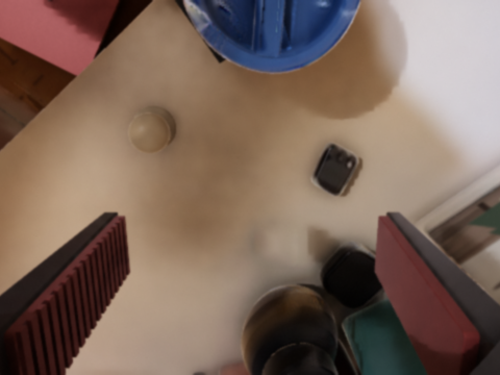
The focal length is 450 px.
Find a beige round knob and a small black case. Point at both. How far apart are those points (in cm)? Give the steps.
Beige round knob: at (143, 131), depth ≈ 27.9 cm
Small black case: at (355, 276), depth ≈ 34.1 cm
Gap in the image plane ≈ 17.7 cm
Depth gap = 34.1 − 27.9 = 6.2 cm
Total distance = √(gap in the image plane² + depth gap²) = √(17.7² + 6.2²) = 18.8 cm
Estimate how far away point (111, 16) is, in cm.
113.8
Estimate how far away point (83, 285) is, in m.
0.118
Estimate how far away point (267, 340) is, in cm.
29.9
